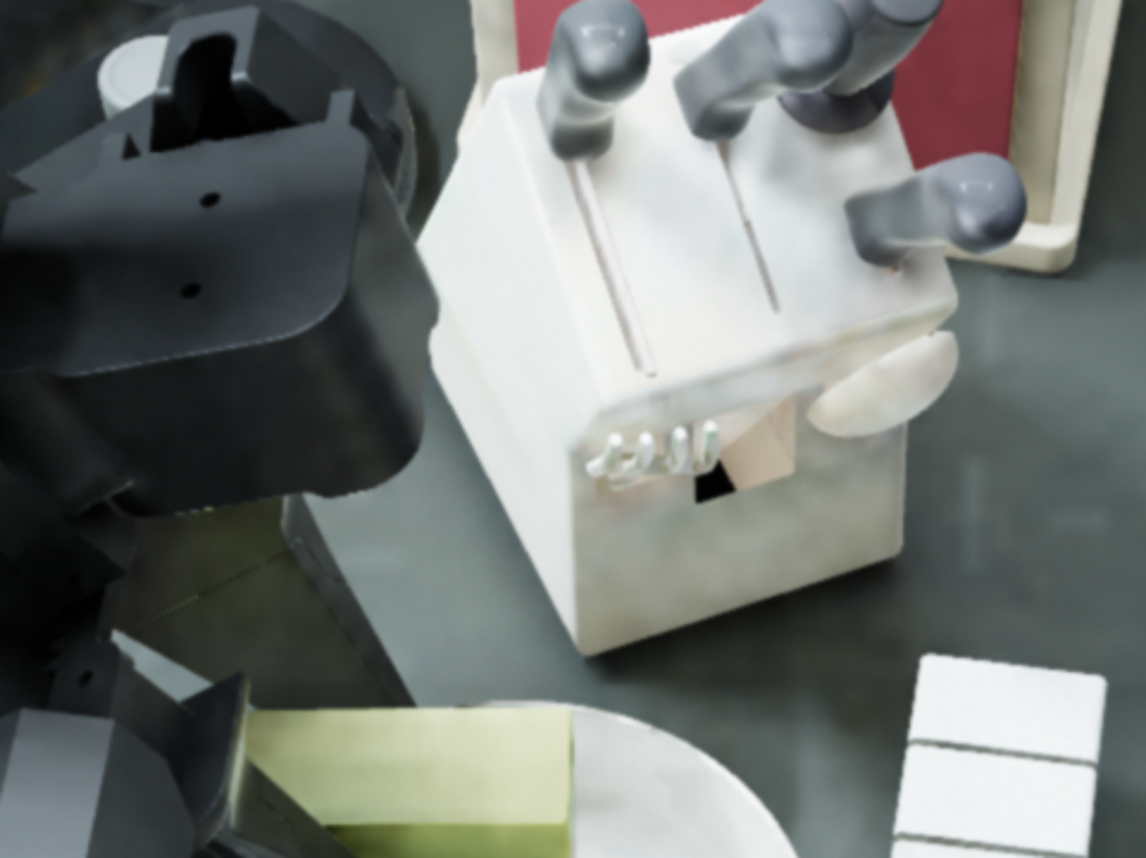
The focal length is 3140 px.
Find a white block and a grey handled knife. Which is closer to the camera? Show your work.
White block: at (961, 709), depth ≈ 62.0 cm
Grey handled knife: at (811, 44), depth ≈ 53.3 cm
Compare the depths: 53.3 < 62.0
Closer: grey handled knife
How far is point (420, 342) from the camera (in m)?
0.467
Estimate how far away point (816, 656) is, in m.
0.673
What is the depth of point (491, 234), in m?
0.612
